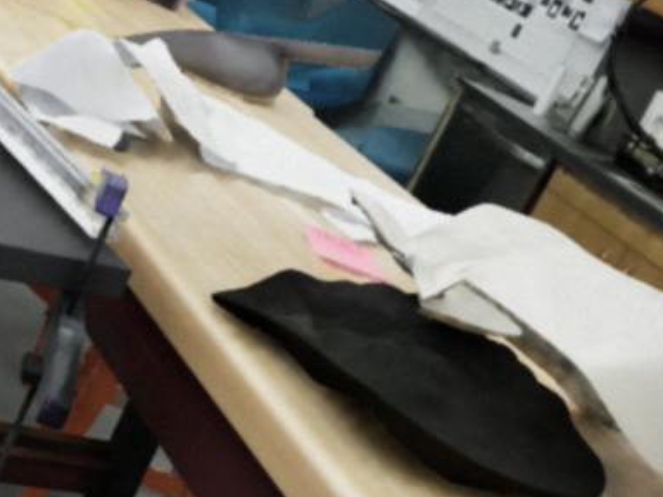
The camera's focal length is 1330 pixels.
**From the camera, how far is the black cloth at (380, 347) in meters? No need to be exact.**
Around 0.85 m

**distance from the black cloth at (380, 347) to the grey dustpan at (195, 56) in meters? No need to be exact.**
Around 1.04 m

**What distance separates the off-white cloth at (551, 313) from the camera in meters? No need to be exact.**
Around 0.87 m

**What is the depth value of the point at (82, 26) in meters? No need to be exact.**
Around 1.79 m

